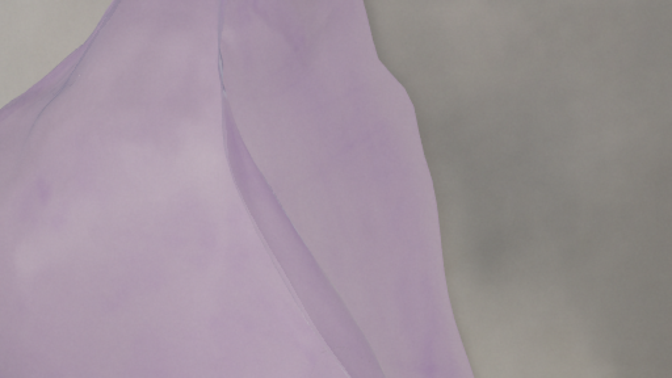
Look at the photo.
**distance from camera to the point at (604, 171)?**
0.128 metres

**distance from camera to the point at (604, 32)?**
0.129 metres

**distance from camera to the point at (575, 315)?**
0.132 metres

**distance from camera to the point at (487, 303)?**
0.146 metres

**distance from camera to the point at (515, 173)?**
0.142 metres

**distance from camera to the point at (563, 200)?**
0.134 metres

